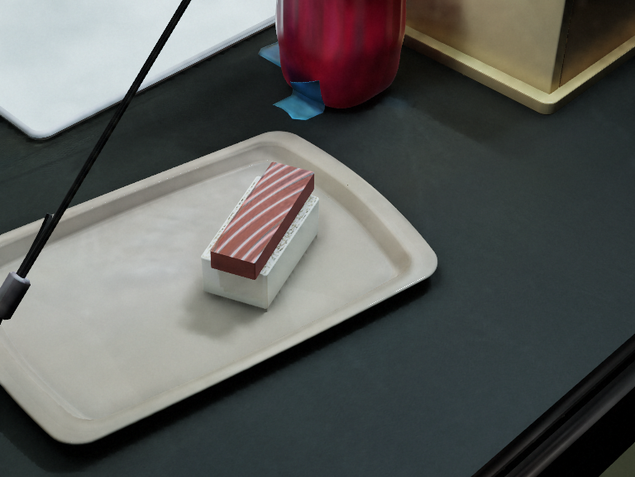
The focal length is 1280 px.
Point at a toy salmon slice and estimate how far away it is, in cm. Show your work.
Pixel: (280, 206)
Edges: (241, 206), (284, 234)
Size in the image = √((284 - 241)² + (234 - 206)²) = 51 px
Actual size ≈ 2.6 cm
Distance from the camera = focal length × actual size / size in the image = 1280 × 2.6 / 51 = 65.3 cm
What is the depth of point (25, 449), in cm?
56.6
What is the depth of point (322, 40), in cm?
72.5
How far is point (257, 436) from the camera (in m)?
0.573
